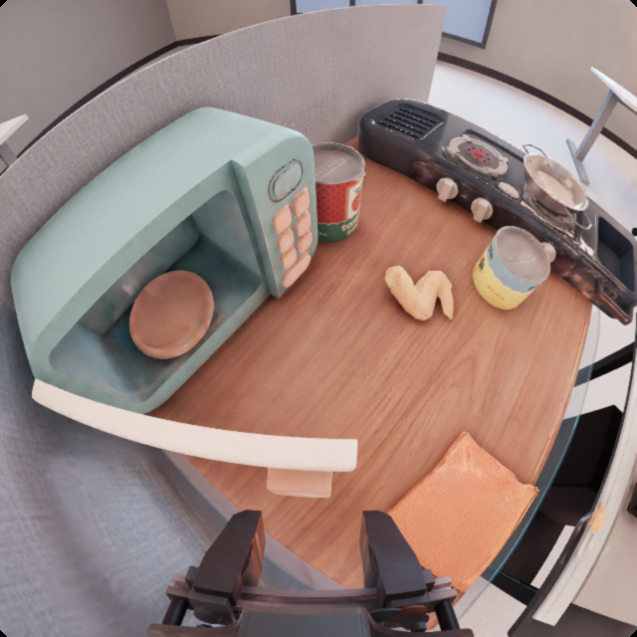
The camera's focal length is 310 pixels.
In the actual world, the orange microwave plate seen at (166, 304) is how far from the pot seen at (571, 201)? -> 0.47 metres
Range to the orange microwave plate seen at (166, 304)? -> 0.25 metres
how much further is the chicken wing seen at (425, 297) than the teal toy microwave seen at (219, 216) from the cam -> 0.05 metres
